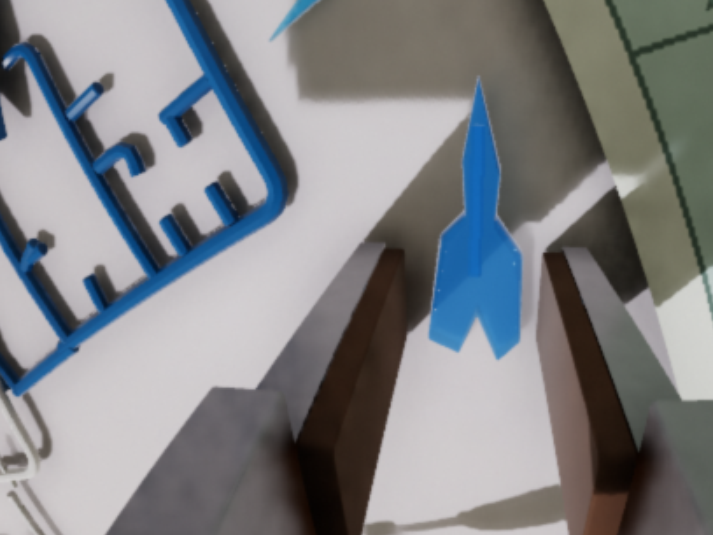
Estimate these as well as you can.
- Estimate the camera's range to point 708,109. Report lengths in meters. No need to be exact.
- Depth: 0.06 m.
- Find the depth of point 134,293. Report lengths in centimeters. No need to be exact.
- I'd estimate 9 cm.
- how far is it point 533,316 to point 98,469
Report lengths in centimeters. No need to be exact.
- Roughly 11 cm.
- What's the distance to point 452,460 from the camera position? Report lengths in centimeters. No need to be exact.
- About 10 cm.
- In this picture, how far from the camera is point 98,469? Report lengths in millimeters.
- 119 mm.
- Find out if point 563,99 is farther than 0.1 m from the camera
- no
